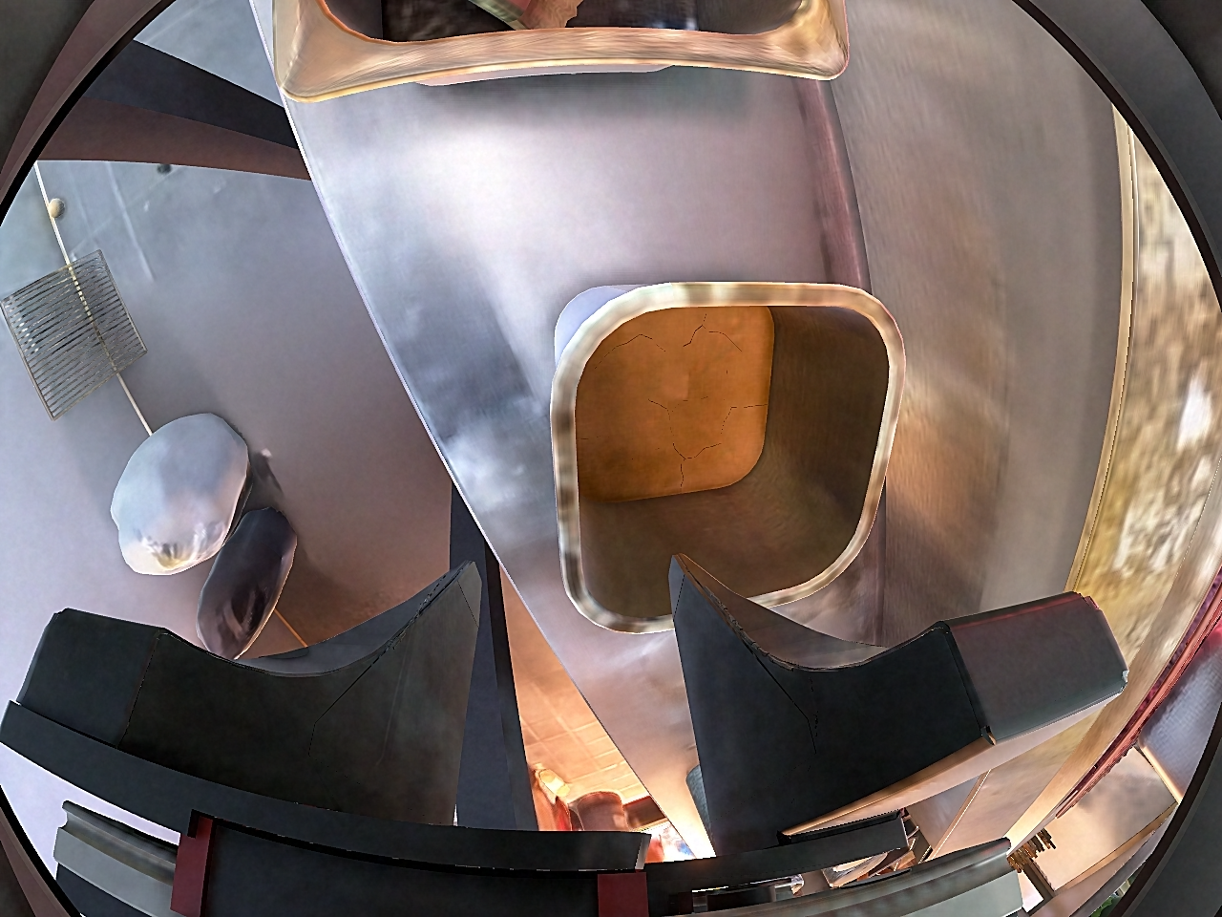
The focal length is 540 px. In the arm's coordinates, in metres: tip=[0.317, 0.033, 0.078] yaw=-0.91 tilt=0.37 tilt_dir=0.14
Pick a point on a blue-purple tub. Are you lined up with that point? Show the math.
Blue-purple tub: at (827, 506)
Where the gripper would land: (524, 389)
Gap right in the picture ≈ 0.125 m
Gap up in the picture ≈ -0.039 m
Picture right, in the arm's axes = (cos(yaw), sin(yaw)) = (cos(-0.91), sin(-0.91)) = (0.614, -0.790)
Picture up, in the arm's axes = (-sin(yaw), cos(yaw)) = (0.790, 0.614)
Move = gap right × picture right + gap up × picture up = 0.125 × (0.614, -0.790) + (-0.039) × (0.790, 0.614) = (0.046, -0.123) m
Target = tip + move = (0.317, 0.033) + (0.046, -0.123) = (0.363, -0.090) m
Distance to move = √(0.046² + (-0.123)²) = 0.131 m
Lined up (within 0.02 m)? 0.131 ≥ 0.02, so no
